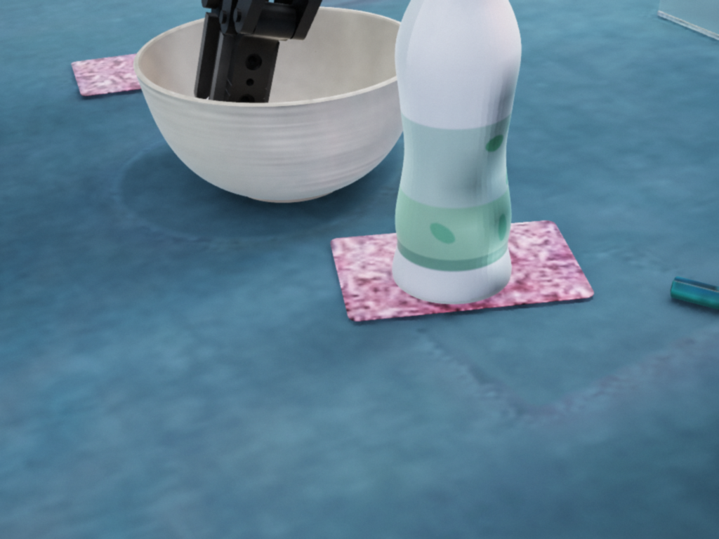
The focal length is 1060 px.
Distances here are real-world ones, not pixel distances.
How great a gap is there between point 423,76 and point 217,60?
0.11 metres

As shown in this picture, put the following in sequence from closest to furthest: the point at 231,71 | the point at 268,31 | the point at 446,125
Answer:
the point at 446,125, the point at 268,31, the point at 231,71

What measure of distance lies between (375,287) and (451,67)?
8.9 cm

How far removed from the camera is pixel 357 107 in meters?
0.38

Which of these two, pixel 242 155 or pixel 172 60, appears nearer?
pixel 242 155

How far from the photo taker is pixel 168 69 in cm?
44.6

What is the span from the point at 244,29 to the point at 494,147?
101 millimetres

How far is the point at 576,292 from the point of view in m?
0.36

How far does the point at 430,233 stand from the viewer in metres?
0.34

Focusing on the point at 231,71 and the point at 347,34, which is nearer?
the point at 231,71

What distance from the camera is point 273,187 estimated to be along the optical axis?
40.4 centimetres

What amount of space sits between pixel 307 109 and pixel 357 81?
99mm

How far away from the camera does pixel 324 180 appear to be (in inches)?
15.92

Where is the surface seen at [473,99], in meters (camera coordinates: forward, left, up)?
(0.318, -0.034, 0.051)

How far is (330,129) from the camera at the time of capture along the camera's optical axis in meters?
0.39

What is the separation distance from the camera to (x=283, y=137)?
382 millimetres

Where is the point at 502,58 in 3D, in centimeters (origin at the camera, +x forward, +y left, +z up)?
(31.5, -4.2, 6.3)
